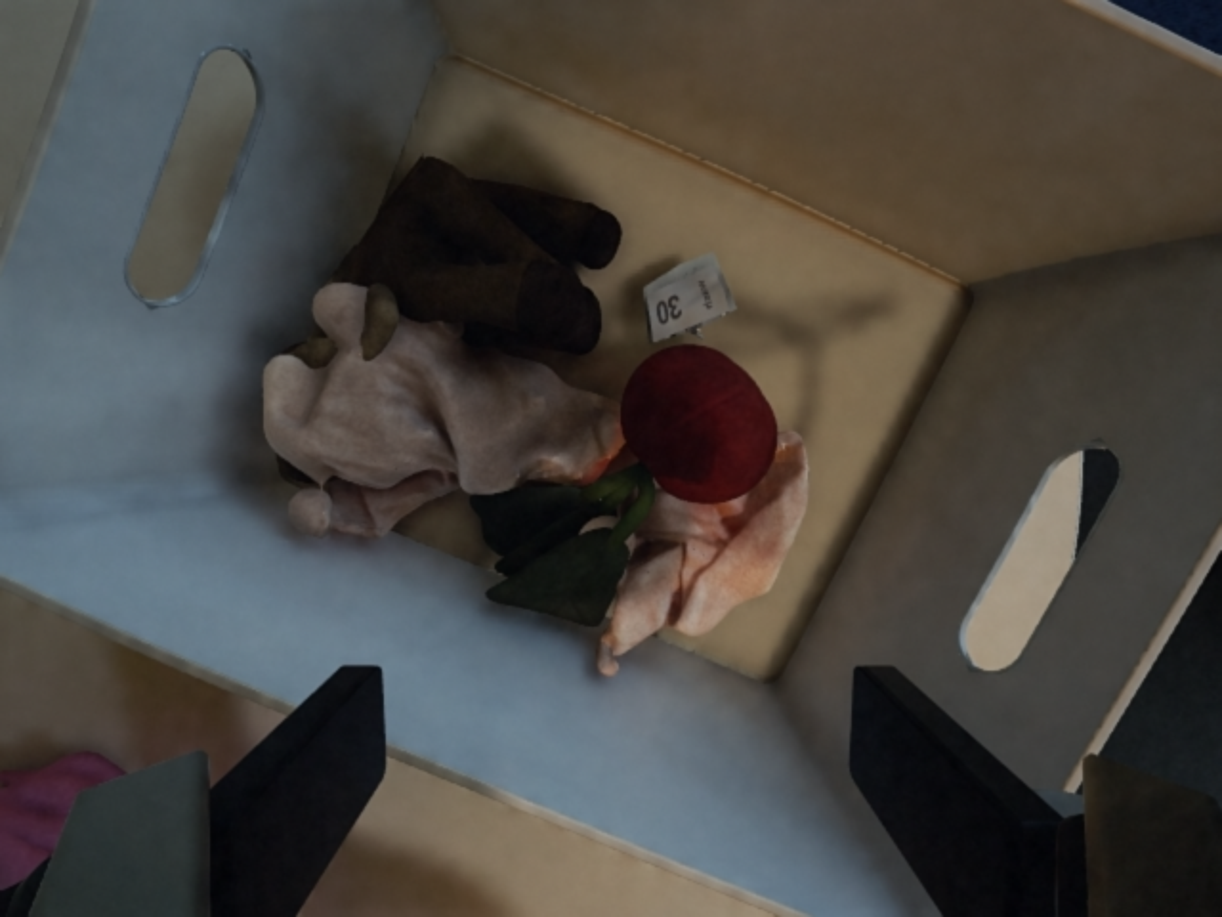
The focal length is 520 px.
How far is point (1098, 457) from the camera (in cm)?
140.9
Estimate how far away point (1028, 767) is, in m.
0.178
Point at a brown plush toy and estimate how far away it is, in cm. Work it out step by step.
Location: (405, 274)
Edges: (351, 248), (599, 302)
Span in the image = sqrt((599 - 351)**2 + (302 - 248)**2) = 254 px
True span ~ 12.4 cm
Distance from the camera = focal length * true span / span in the image = 520 * 12.4 / 254 = 25.4 cm
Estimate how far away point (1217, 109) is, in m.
0.153
